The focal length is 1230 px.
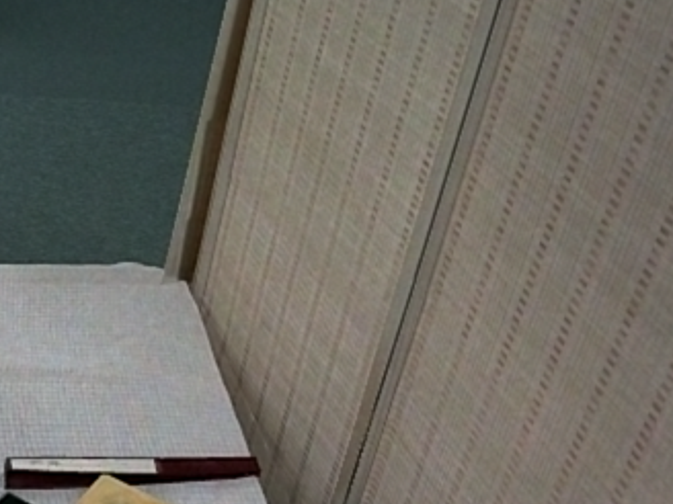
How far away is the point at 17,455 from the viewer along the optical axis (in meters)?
1.495

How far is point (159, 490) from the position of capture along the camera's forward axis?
4.938ft

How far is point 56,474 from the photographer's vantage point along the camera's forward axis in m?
1.449

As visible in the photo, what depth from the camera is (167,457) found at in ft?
5.052

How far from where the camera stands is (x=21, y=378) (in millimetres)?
1627

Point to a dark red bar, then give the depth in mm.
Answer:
(42,466), 1451 mm
